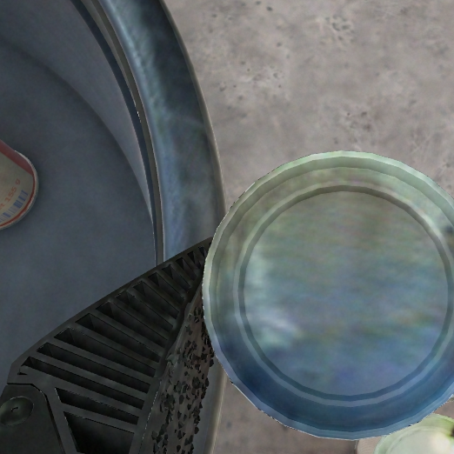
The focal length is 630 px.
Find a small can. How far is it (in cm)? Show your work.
Location: (297, 297)
Edges: (346, 150), (346, 439)
Span in the image = 439 - 150 = 289 px
Actual span ~ 5.1 cm
Distance from the camera = focal length * actual span / span in the image = 630 * 5.1 / 289 = 11.1 cm
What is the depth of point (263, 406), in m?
0.10
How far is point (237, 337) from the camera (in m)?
0.11
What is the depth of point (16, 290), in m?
0.35
